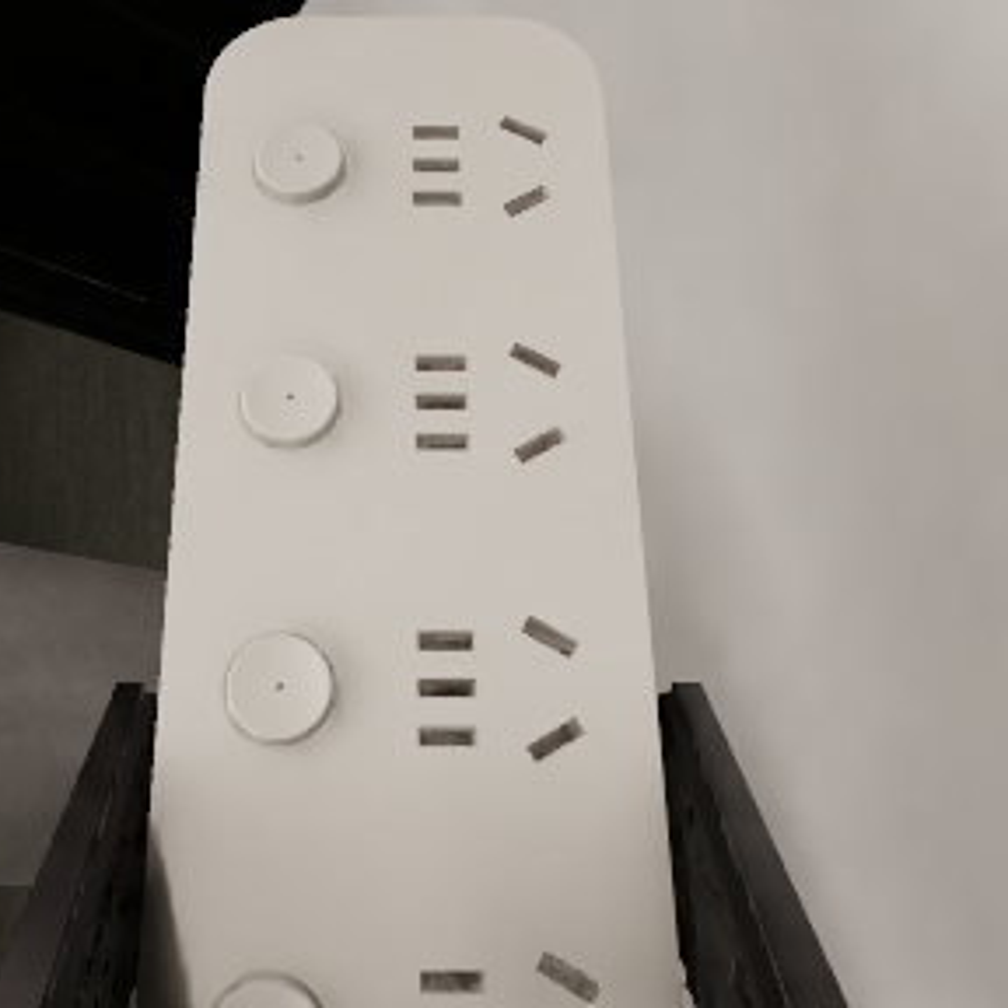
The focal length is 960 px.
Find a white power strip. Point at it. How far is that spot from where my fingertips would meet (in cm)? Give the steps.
Where the fingertips would meet: at (408, 744), depth ≈ 14.1 cm
White power strip: at (358, 701), depth ≈ 12.8 cm
Ahead = object depth - fingertip depth = 12.8 - 14.1 = -1.3 cm
Right of the fingertips ≈ -0.7 cm
Down from the fingertips ≈ -0.9 cm
Total distance = √(ahead² + right² + down²) = √((-1.3)² + (-0.7)² + (-0.9)²) = 1.7 cm
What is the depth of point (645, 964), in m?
0.118
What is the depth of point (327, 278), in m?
0.148
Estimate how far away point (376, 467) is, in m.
0.138
